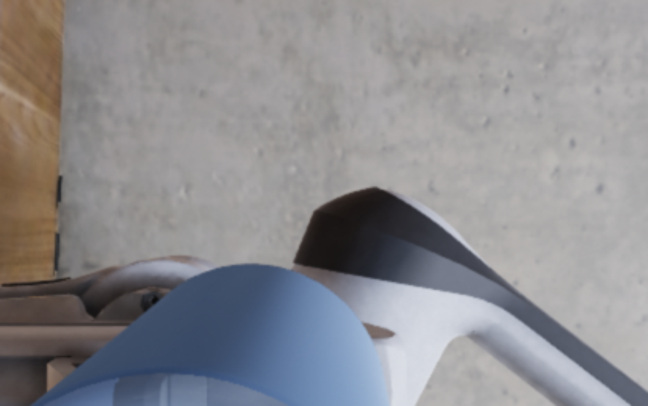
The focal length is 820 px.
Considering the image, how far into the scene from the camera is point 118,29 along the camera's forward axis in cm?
89.6

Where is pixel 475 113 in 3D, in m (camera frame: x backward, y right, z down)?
(-0.915, 0.166, -0.099)

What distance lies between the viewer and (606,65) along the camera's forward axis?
929mm

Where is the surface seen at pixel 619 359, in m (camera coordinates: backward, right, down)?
(-0.906, 0.314, 0.167)

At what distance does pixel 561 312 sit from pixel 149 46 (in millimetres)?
536

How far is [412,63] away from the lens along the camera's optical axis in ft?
3.001

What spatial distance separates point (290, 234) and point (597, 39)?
40.4 centimetres

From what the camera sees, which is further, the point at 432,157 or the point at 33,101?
the point at 432,157

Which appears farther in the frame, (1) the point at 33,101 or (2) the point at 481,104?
(2) the point at 481,104

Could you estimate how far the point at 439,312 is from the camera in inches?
17.10

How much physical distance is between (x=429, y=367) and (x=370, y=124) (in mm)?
490

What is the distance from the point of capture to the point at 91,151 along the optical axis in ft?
2.900

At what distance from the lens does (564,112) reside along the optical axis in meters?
0.922

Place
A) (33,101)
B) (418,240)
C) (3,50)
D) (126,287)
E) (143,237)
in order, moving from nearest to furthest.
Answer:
(126,287) → (418,240) → (3,50) → (33,101) → (143,237)

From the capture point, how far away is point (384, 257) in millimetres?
424

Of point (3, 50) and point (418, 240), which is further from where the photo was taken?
point (3, 50)

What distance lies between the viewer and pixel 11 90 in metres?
0.711

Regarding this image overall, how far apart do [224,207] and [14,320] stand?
0.549m

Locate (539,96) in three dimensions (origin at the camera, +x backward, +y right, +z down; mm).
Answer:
(-921, 237, -118)

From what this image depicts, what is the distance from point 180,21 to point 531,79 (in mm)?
396

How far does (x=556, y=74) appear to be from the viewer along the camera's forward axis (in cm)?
92.4

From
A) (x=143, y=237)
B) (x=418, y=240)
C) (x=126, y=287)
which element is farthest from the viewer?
(x=143, y=237)

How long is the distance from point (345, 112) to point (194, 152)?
17.2cm
